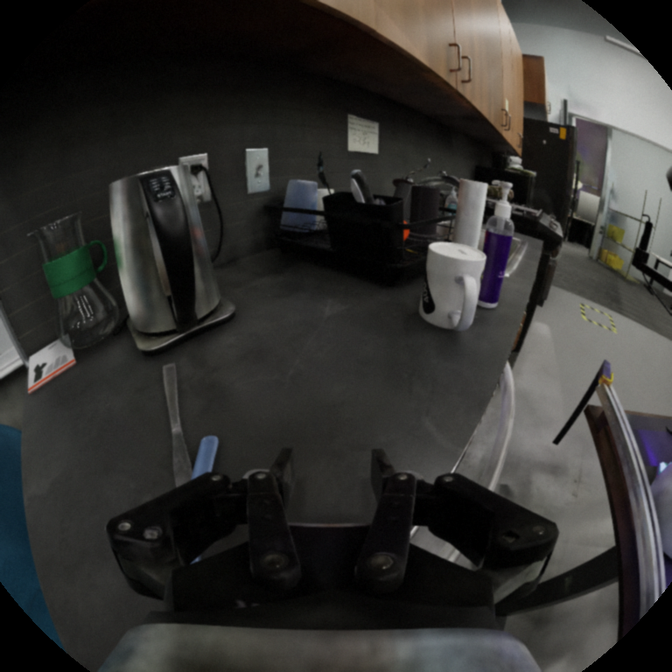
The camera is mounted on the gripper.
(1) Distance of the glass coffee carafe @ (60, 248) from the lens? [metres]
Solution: 0.272 meters.
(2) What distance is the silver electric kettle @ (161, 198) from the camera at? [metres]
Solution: 0.234 meters.
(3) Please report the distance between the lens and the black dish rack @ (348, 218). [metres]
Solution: 0.464 meters.
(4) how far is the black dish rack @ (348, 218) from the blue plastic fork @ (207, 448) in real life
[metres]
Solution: 0.408 meters.
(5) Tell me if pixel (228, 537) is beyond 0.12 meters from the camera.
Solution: Yes.
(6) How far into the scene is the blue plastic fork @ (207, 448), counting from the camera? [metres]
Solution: 0.223 meters.
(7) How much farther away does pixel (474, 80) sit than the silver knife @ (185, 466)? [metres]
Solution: 0.462 meters.
